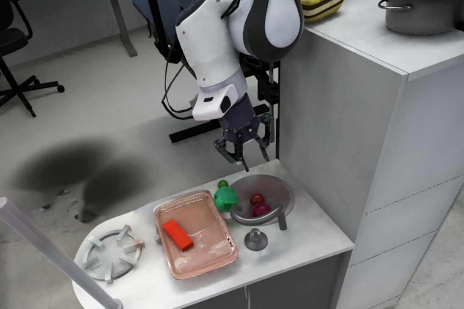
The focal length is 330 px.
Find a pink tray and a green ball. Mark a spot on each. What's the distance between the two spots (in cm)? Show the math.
Pink tray: pixel (201, 221), depth: about 75.9 cm
Green ball: pixel (225, 199), depth: about 72.1 cm
Difference across the image: about 7.2 cm
Depth difference = 75.9 - 72.1 = 3.8 cm
Distance = sqrt(difference across the image^2 + depth difference^2) = sqrt(7.2^2 + 3.8^2) = 8.1 cm
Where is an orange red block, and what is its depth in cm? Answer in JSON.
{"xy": [186, 244], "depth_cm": 70.0}
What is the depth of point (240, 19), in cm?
54.3
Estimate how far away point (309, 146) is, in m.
0.700
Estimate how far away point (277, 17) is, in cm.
50.0
